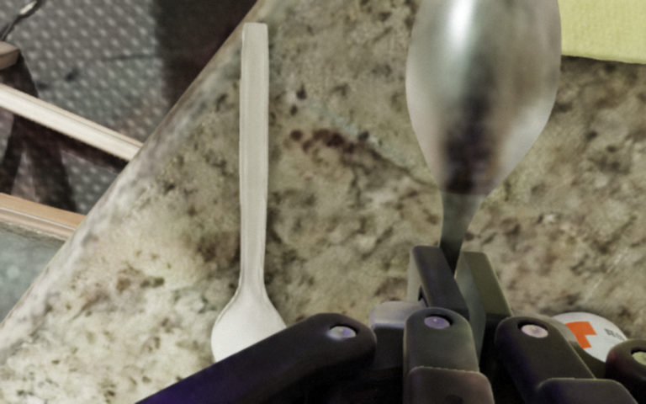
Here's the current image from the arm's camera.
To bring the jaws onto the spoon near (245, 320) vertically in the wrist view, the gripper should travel 73 mm down.
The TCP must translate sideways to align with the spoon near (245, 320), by 68 mm to the left.
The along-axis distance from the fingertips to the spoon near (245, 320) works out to 115 mm.
